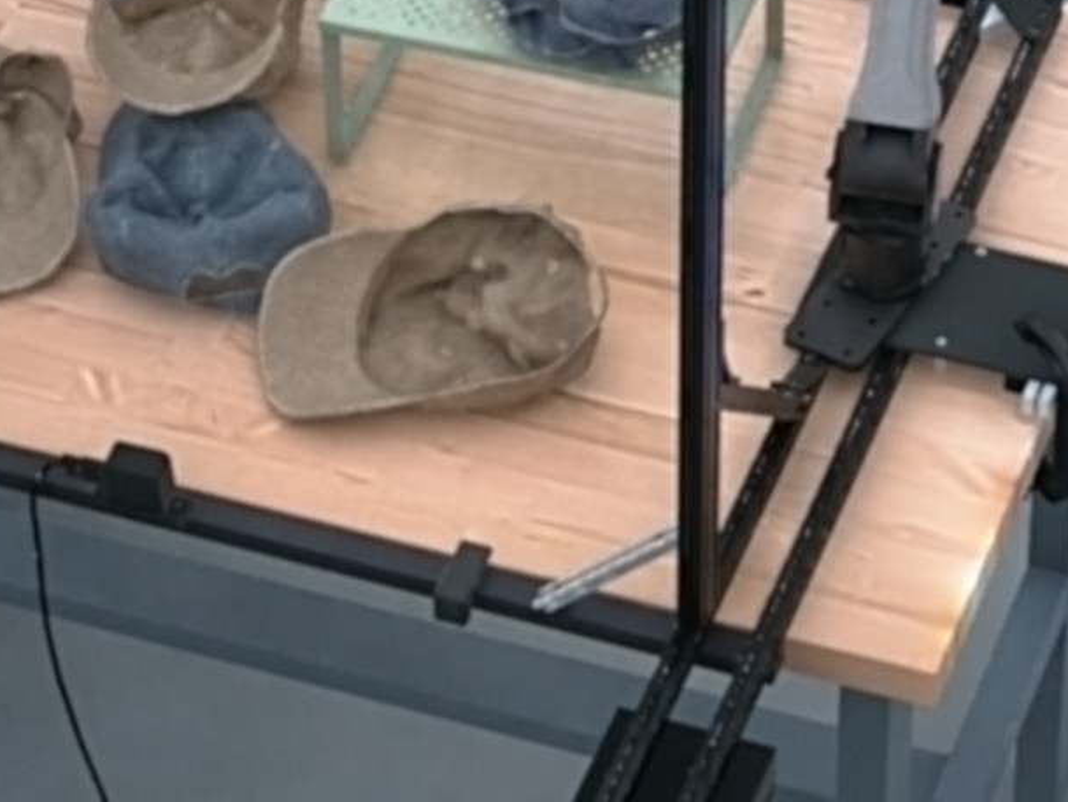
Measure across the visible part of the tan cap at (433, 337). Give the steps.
True size ≈ 15.6 cm
Endpoints: (428, 214), (437, 408)
Size in the image = √((437 − 428)² + (408 − 214)²) = 194 px
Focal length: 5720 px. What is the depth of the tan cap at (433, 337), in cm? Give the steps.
Depth = focal length × true size ÷ size in the image = 5720 × 15.6 ÷ 194 = 460.0 cm
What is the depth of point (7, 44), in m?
4.696
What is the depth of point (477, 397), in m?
4.339
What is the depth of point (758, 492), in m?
4.286
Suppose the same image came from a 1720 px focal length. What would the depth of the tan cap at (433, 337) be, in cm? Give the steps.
Depth = focal length × true size ÷ size in the image = 1720 × 15.6 ÷ 194 = 138.3 cm
